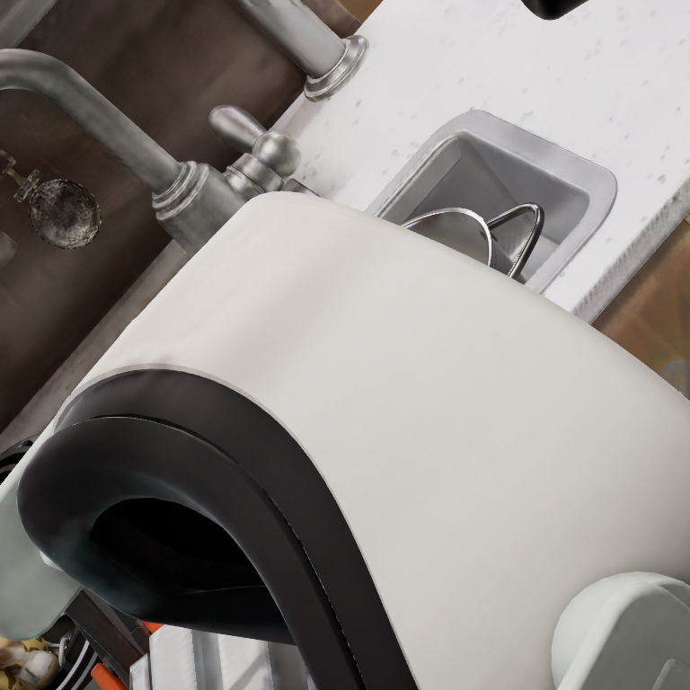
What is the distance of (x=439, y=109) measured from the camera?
1171mm

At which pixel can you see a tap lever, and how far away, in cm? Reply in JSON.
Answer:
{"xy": [279, 155], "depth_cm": 116.0}

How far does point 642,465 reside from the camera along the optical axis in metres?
0.393

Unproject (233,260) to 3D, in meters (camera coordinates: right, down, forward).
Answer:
(-0.023, -0.017, 0.481)

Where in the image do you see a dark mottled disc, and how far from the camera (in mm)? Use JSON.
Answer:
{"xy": [74, 214], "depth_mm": 1226}

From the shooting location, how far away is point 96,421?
478 mm

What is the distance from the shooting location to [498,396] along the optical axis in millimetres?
404

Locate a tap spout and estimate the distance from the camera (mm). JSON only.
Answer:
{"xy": [18, 65], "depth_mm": 1103}

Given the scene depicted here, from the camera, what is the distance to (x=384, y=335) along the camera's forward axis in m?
0.428

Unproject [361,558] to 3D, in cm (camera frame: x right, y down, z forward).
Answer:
(0.3, 3.7, 40.1)

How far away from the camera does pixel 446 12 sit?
1.240 meters

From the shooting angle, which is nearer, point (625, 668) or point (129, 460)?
point (625, 668)

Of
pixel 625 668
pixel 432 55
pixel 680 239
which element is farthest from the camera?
pixel 432 55

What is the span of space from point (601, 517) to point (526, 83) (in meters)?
0.749

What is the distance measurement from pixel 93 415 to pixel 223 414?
47mm

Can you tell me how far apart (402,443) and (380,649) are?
3.8cm

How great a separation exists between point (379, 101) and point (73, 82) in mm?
185

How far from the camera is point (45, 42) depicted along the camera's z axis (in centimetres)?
124.8

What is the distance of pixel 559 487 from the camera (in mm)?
393

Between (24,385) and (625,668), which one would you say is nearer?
(625,668)
